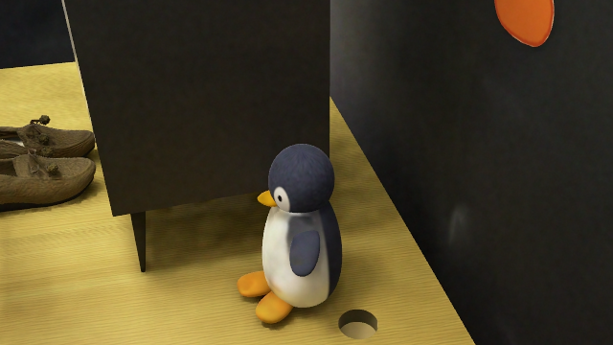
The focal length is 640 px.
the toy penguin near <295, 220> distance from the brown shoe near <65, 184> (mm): 488
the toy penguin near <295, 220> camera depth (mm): 838
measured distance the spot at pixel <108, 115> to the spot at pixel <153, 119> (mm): 56
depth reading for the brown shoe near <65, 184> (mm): 1112
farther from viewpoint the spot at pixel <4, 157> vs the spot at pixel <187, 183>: spot at pixel <4, 157>
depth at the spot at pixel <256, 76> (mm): 848
